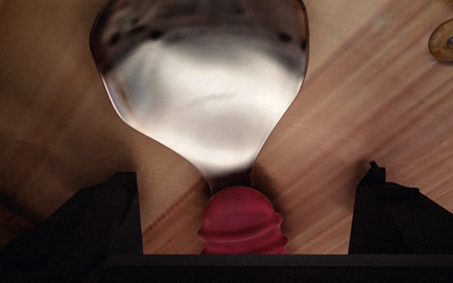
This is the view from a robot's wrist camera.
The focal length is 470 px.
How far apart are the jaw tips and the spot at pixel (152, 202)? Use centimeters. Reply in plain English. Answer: The distance separating the spot at pixel (152, 202) from the fingertips is 2.2 cm.
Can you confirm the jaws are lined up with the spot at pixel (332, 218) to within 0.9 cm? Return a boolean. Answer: False
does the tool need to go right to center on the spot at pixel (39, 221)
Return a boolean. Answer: False
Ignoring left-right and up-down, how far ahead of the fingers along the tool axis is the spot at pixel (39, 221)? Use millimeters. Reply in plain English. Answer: The axial distance from the jaws to the spot at pixel (39, 221) is 7 mm.
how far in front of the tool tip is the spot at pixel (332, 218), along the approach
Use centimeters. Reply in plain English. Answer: Looking down the gripper's axis, the fingertips are behind the spot at pixel (332, 218) by 0.7 cm.
